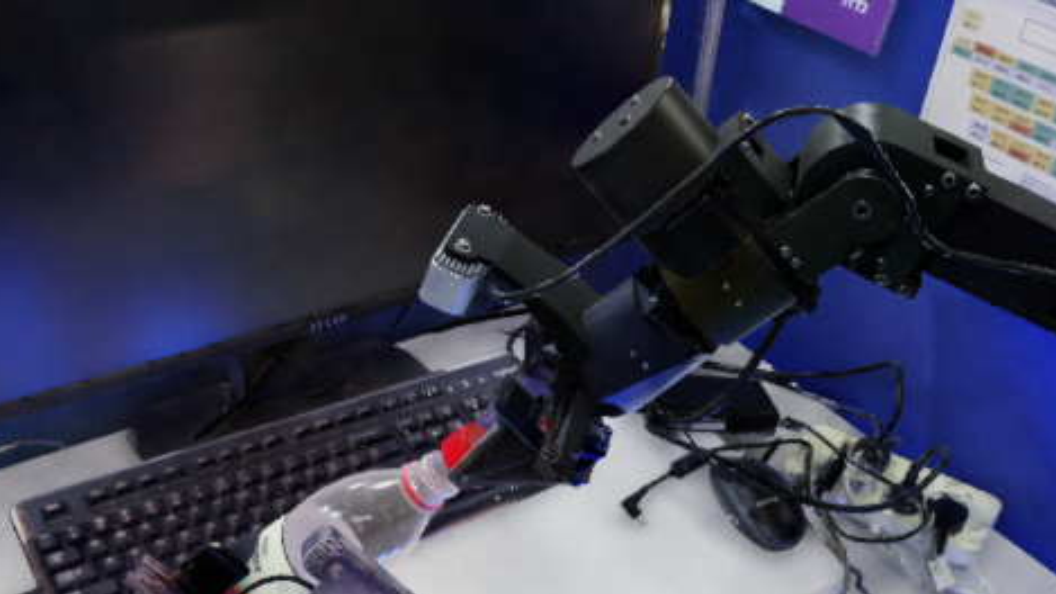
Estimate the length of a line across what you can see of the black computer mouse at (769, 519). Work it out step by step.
Physical size ≈ 8.8 cm
Edges: (711, 490), (802, 537)
Apparent size = √((802 - 711)² + (537 - 490)²) = 102 px
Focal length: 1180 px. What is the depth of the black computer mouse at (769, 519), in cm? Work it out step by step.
Depth = focal length × physical size / apparent size = 1180 × 8.8 / 102 = 101.8 cm
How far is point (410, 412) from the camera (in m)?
1.011
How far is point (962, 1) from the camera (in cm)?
95.4
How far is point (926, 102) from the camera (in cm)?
101.1
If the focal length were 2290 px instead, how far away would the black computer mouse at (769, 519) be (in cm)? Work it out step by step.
Depth = focal length × physical size / apparent size = 2290 × 8.8 / 102 = 197.6 cm
